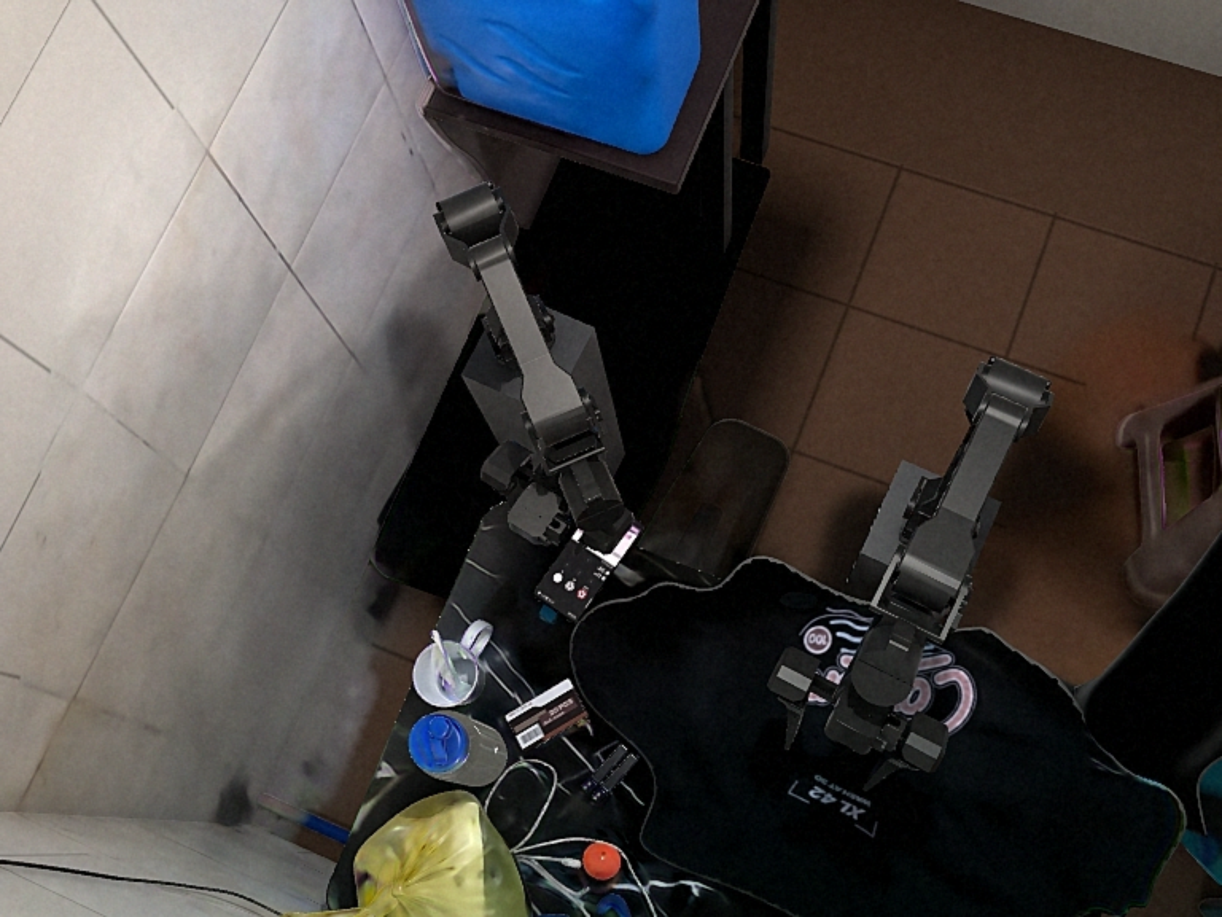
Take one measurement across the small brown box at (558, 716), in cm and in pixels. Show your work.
Physical size ≈ 9.4 cm
Opposite edges: (516, 738), (582, 705)
Apparent size = √((582 - 516)² + (738 - 705)²) = 74 px
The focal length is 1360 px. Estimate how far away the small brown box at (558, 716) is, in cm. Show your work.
Depth = focal length × physical size / apparent size = 1360 × 9.4 / 74 = 172.8 cm
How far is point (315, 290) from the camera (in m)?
1.88
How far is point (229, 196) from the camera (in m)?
1.57
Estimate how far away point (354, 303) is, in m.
2.02
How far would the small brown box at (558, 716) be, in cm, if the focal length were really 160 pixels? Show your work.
Depth = focal length × physical size / apparent size = 160 × 9.4 / 74 = 20.3 cm
